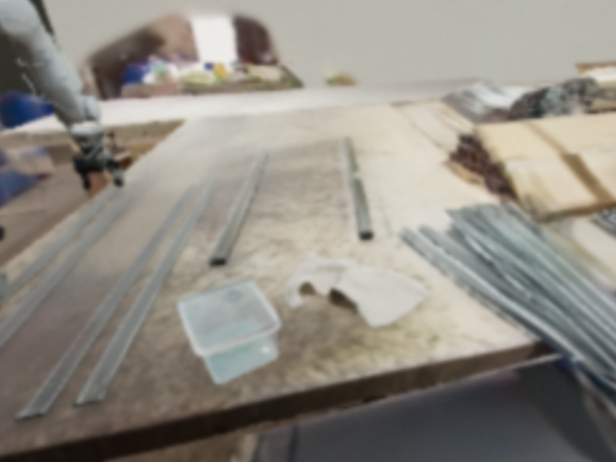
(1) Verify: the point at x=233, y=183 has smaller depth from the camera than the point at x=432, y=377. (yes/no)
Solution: No.
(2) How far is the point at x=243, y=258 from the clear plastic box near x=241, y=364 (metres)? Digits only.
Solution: 0.413
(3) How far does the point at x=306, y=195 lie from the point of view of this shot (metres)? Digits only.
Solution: 1.440
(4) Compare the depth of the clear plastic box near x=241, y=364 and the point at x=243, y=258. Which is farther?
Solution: point at x=243, y=258
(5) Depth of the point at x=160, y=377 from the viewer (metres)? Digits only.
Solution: 0.756
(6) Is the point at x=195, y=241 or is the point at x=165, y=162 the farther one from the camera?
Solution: point at x=165, y=162
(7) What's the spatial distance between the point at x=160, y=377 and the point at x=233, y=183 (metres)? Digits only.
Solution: 0.978
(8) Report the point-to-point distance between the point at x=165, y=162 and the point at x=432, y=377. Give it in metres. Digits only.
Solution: 1.634
